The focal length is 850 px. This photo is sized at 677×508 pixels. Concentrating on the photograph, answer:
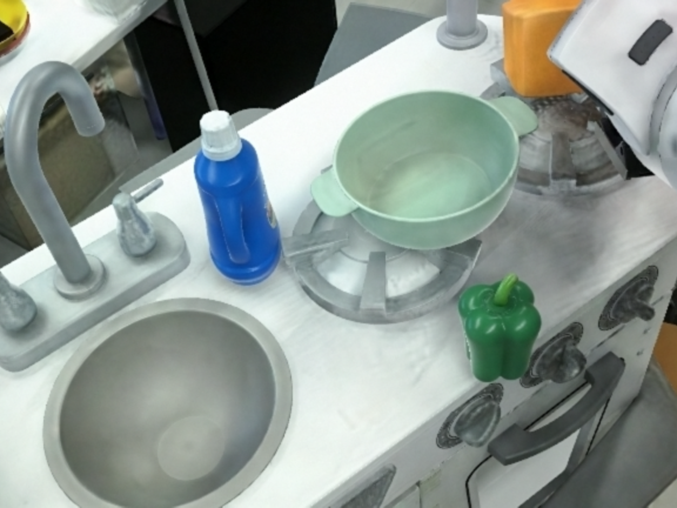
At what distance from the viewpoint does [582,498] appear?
0.726m

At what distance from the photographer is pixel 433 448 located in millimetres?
568

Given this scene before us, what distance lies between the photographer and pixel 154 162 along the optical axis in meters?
1.952

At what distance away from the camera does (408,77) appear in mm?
722

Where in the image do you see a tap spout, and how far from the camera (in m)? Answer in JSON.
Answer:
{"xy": [64, 251], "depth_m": 0.559}

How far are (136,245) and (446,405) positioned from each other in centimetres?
24.0

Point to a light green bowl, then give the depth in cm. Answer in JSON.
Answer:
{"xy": [447, 194], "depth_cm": 58.2}

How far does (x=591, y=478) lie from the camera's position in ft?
2.420

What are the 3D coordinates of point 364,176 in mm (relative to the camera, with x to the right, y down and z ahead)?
(18, -54, 597)

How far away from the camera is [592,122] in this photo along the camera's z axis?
0.634 m

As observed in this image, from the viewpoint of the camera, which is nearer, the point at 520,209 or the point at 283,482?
the point at 283,482

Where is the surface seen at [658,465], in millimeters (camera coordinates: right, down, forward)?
(273, 180, 742)

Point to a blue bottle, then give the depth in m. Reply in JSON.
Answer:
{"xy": [228, 202], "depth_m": 0.533}

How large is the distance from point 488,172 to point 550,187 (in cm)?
5.4

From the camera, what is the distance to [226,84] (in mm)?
1676

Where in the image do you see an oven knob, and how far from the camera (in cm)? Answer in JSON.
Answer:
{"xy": [564, 360], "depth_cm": 58.5}

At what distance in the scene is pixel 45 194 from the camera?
1.716 ft

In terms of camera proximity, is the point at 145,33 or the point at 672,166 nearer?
the point at 672,166

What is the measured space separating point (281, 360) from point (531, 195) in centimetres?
22.1

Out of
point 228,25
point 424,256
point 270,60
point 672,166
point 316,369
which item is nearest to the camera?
point 672,166

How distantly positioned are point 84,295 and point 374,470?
0.764 feet

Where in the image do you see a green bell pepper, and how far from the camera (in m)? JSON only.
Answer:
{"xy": [497, 325], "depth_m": 0.490}
